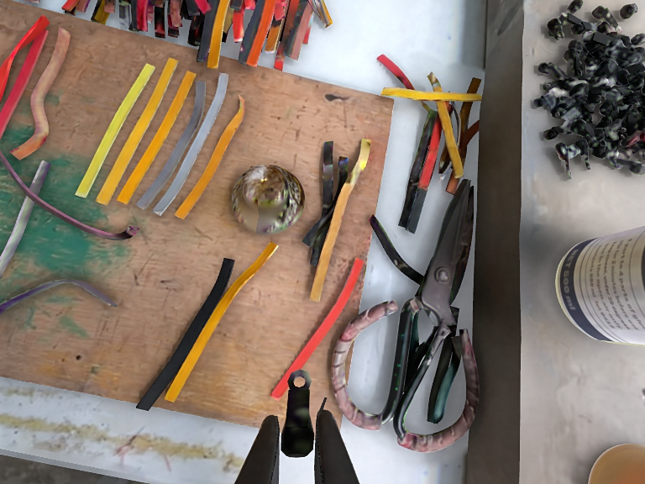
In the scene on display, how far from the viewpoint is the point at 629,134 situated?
23.7 centimetres

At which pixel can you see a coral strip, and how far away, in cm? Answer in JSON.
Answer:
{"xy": [353, 274], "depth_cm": 25.9}

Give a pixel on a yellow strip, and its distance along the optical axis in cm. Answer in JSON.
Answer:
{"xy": [438, 95], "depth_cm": 29.1}

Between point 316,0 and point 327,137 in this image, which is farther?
point 316,0

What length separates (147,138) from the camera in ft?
0.893

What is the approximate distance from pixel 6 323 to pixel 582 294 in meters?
0.414

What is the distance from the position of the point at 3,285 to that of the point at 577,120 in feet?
1.522

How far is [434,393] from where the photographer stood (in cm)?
25.6

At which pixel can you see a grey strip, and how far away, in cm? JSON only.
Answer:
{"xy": [185, 136], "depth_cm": 27.3}

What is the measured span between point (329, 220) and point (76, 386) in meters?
0.237

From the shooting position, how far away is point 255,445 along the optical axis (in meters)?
0.073

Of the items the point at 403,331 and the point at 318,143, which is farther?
the point at 318,143

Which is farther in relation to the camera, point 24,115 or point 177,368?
point 24,115

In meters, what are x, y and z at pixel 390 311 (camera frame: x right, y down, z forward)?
(0.057, 0.058, 0.249)

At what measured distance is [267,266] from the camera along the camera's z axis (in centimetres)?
26.0

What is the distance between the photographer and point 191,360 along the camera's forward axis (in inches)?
9.36

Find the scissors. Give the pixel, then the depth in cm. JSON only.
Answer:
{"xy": [460, 217], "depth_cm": 27.9}

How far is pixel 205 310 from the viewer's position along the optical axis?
0.800 ft

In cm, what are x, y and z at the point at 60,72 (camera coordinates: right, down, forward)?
(-24.3, -15.7, 27.7)

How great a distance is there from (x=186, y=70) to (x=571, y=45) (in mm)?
340

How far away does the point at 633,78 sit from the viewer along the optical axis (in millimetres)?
241
